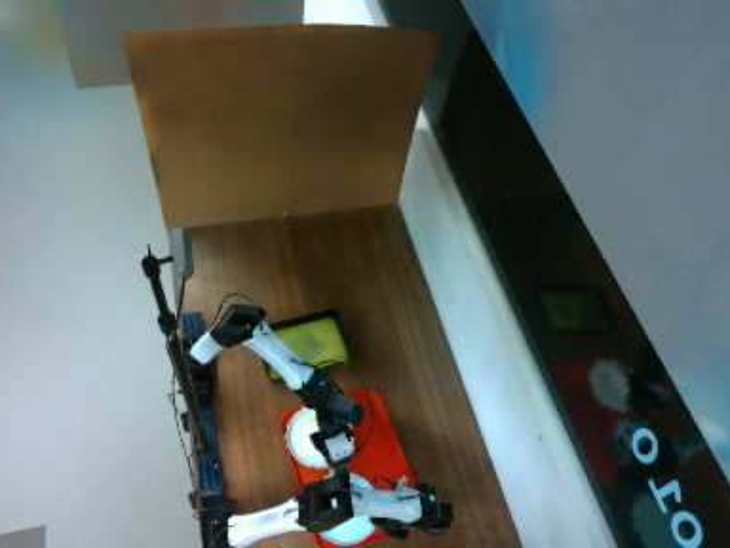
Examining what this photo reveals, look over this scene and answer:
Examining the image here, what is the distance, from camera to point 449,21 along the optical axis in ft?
6.073

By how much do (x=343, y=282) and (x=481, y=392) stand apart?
57.9cm

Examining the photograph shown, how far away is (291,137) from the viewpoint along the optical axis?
2018 millimetres

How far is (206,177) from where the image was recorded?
206.3 cm

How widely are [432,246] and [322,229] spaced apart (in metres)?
0.405

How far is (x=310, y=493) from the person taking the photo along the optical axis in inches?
56.11

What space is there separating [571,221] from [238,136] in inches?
40.50

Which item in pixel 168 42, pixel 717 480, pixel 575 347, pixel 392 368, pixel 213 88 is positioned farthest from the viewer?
pixel 392 368

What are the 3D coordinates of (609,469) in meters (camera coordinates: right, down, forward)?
(0.500, 0.399, 1.373)

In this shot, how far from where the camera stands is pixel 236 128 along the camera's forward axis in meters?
1.929

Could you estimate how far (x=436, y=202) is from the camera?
202.6cm

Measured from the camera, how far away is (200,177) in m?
2.057

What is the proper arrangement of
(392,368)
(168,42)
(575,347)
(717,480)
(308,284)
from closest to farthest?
(717,480), (575,347), (168,42), (392,368), (308,284)

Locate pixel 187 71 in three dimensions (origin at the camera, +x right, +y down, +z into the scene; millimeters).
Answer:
(-464, -528, 1711)

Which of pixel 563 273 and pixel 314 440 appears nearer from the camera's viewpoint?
pixel 563 273

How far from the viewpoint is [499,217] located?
1.712m

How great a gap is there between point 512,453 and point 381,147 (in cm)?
102.7

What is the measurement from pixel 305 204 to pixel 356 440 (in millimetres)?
843

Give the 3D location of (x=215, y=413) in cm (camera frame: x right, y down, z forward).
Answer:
(-41.9, 39.2, 184.3)

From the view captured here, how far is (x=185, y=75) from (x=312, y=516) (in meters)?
1.142

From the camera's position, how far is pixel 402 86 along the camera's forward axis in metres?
1.952

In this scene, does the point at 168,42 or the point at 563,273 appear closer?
the point at 563,273

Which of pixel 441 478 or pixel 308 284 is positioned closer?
pixel 441 478
